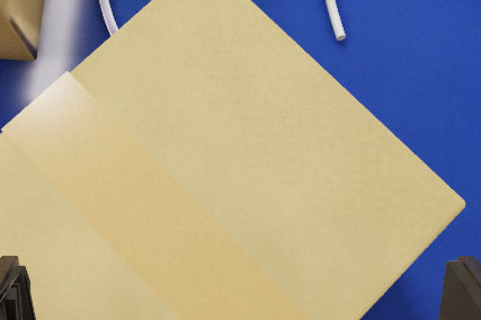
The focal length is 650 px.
Input: how much further forward from the gripper tips to the point at (153, 190)
Answer in a sentence.
Output: Along the gripper's pointing direction, the point at (153, 190) lies ahead of the fingertips by 18.6 centimeters.
Input: What side-to-side motion aligns the claw with the point at (153, 190)? Answer in a sentence.
Output: Seen from the wrist camera, the point at (153, 190) is offset from the fingertips by 3.7 centimeters to the left.
Input: 50 centimeters forward along the gripper axis — would that still leave it short of the point at (234, 44)? True or false?
Output: false
